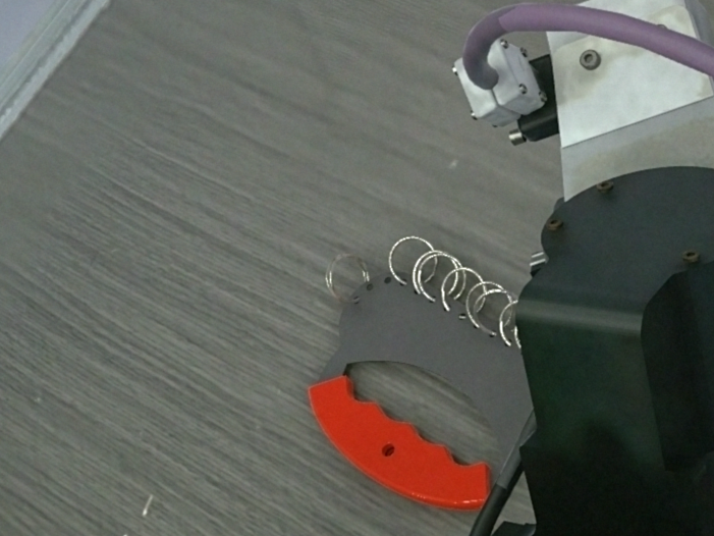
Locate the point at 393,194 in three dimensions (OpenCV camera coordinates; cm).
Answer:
(1.7, -3.5, 126.0)

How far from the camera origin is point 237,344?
4.128ft

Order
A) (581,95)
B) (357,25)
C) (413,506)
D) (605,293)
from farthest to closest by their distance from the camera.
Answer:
(357,25) → (413,506) → (581,95) → (605,293)

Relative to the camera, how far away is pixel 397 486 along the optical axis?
3.809 ft

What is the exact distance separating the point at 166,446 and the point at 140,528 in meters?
0.04

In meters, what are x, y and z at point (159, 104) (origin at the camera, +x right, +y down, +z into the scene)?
(-0.101, -0.084, 1.368)

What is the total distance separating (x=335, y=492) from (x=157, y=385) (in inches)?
5.01

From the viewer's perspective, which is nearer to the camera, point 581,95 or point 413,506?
point 581,95

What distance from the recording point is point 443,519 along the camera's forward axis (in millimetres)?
1150

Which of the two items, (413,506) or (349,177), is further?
(349,177)

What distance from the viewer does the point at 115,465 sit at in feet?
4.12

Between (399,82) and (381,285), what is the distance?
0.12 m

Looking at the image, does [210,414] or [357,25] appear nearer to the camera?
[210,414]

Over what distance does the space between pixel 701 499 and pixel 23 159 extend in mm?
794

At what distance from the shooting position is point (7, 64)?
4.964 feet

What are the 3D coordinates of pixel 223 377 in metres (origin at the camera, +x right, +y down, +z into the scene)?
(-0.062, 0.051, 1.252)

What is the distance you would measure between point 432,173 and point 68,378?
0.675ft

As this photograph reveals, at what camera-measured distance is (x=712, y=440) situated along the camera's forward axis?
0.67 m

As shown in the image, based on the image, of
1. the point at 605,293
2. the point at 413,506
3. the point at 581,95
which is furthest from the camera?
the point at 413,506

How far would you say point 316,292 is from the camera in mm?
1251

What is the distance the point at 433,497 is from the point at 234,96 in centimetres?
28.6

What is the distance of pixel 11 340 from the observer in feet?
4.37

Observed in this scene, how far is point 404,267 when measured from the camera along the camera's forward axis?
1.23 m
